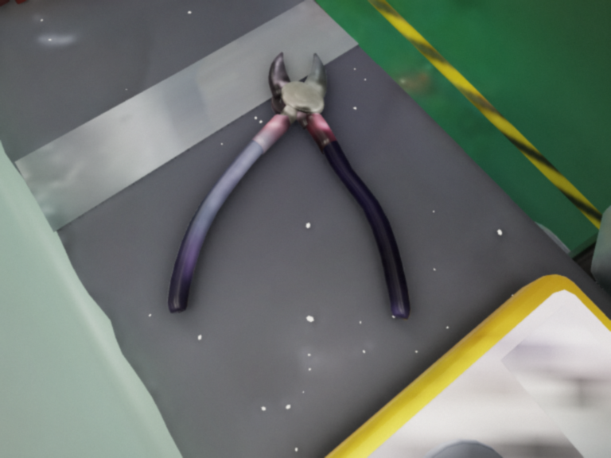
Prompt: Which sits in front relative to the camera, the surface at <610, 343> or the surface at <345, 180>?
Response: the surface at <610, 343>

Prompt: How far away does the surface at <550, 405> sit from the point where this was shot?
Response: roughly 19.0 centimeters

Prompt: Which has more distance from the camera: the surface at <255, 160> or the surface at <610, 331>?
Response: the surface at <255, 160>

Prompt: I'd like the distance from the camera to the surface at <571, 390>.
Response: roughly 19.3 centimeters

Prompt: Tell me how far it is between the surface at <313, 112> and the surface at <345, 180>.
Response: roughly 4.7 centimeters

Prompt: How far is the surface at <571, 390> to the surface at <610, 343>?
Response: roughly 2.9 centimeters

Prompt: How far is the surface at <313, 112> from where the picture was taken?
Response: roughly 27.1 centimeters

